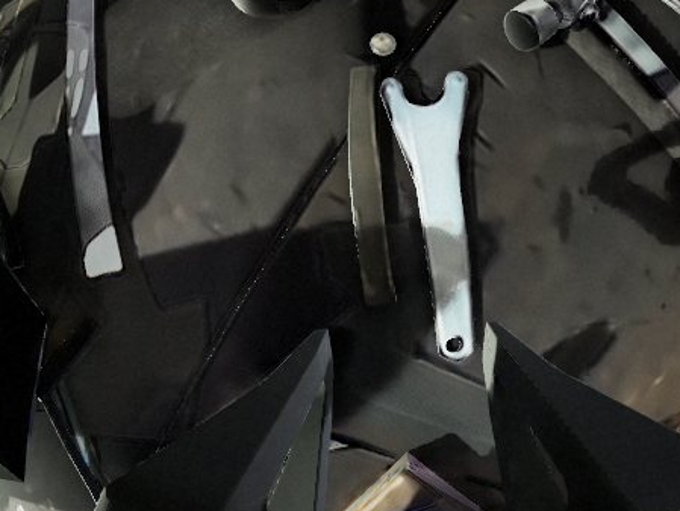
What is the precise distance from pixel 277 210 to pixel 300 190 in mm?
15

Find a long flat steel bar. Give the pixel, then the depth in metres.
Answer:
[91, 199], 0.223 metres

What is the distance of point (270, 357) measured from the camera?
21.6 centimetres

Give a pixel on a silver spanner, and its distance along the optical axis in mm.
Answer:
(424,159), 197 mm

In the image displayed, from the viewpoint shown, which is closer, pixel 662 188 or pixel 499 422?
pixel 499 422

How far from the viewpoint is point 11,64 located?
0.237 meters

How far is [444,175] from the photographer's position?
197 mm

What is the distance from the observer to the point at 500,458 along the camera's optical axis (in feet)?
0.318

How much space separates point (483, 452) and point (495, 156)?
150mm

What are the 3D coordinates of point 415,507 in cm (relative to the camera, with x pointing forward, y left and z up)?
(19.0, -3.3, -12.3)

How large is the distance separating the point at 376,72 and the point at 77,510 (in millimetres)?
338

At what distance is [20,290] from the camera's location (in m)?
0.200

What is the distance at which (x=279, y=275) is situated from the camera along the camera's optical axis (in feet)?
0.702

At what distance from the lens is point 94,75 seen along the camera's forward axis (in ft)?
0.728

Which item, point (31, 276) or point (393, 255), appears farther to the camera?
point (31, 276)

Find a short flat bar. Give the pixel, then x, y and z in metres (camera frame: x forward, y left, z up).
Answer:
[368,246], at (0.202, -0.013, 0.004)

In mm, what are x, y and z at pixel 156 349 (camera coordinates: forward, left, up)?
(224, 100, -51)

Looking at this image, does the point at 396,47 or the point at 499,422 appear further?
the point at 396,47

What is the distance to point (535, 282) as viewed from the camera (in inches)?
7.82

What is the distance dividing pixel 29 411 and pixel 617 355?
303 mm
